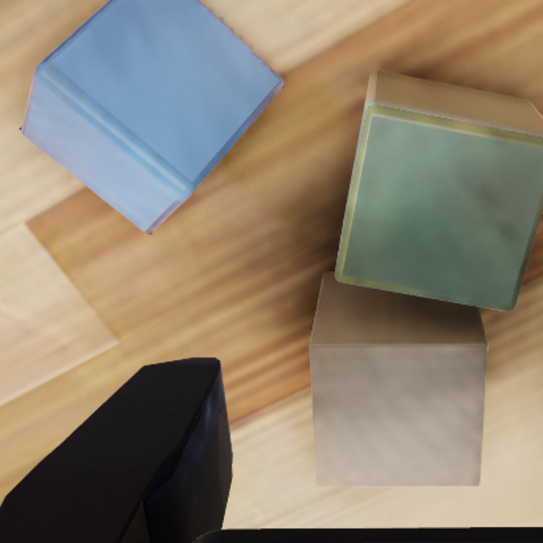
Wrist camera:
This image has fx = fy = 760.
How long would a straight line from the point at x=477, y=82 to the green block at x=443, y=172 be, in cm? 3
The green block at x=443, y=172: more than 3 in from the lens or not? Yep.
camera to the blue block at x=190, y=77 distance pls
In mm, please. 129
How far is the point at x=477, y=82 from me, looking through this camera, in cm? 13
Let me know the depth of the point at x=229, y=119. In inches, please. 5
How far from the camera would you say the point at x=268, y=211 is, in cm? 15
